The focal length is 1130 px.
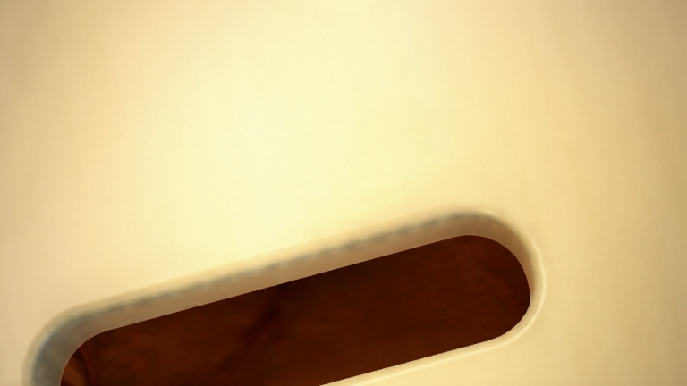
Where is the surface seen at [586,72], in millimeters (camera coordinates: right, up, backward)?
(29, 14, -135)

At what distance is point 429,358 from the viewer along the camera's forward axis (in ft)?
0.41

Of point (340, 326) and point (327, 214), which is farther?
point (340, 326)

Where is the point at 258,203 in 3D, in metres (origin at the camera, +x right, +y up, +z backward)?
(-0.010, -0.001, -0.134)

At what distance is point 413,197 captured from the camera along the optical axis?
0.434 ft

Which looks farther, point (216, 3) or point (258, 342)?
point (258, 342)

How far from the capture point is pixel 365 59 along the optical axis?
0.14 meters

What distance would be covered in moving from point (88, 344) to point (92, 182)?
0.152ft

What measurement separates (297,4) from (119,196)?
0.107 feet

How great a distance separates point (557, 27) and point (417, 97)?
0.063 feet

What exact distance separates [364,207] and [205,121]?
0.90 inches

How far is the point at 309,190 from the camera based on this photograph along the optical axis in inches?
5.27

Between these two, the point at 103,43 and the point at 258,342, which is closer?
the point at 103,43

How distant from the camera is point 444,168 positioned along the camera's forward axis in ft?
0.44

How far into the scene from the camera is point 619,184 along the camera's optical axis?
0.13 meters

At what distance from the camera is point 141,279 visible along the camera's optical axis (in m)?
0.13

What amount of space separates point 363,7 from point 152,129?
1.19 inches

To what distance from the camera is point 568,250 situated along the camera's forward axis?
5.05 inches

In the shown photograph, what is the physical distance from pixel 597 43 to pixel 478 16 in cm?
1.5

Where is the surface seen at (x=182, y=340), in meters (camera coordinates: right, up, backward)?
(-0.025, -0.023, -0.175)

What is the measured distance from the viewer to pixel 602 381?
0.405 feet
